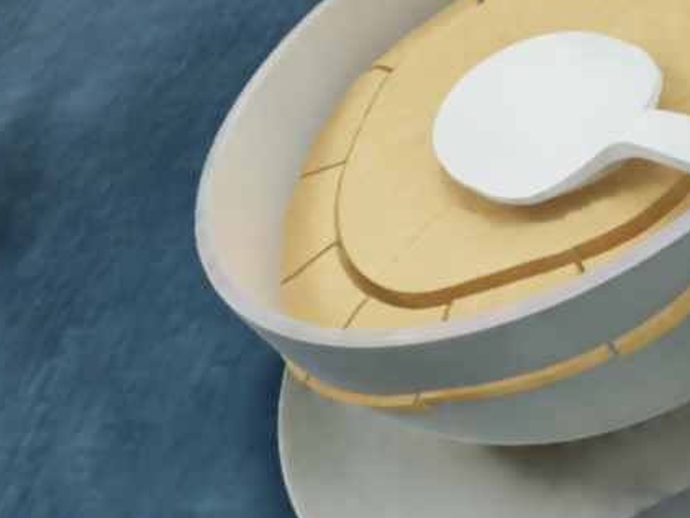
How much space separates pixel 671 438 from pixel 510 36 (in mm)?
78

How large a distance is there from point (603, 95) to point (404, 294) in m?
0.04

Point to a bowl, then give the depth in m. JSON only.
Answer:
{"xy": [256, 195], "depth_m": 0.264}

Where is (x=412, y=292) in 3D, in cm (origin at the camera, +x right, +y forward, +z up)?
(1.1, 22.3, -0.5)

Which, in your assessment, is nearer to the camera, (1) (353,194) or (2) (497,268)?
(2) (497,268)

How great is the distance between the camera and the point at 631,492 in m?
0.23

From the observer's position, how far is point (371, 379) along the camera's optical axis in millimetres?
209

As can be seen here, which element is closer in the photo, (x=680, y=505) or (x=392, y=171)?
(x=680, y=505)

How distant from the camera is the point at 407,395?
0.21m

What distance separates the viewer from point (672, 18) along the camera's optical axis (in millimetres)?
235

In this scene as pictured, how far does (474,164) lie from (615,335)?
50 millimetres

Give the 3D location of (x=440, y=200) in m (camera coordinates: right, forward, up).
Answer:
(0.016, 0.239, 0.010)

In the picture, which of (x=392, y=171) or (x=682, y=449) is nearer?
(x=682, y=449)

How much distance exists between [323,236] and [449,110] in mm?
32

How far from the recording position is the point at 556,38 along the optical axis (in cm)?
24.2

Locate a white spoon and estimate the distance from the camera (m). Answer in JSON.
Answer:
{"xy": [597, 99], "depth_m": 0.231}

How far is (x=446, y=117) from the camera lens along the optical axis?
0.24 meters

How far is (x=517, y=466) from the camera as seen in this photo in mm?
246

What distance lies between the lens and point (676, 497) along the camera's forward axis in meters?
0.20
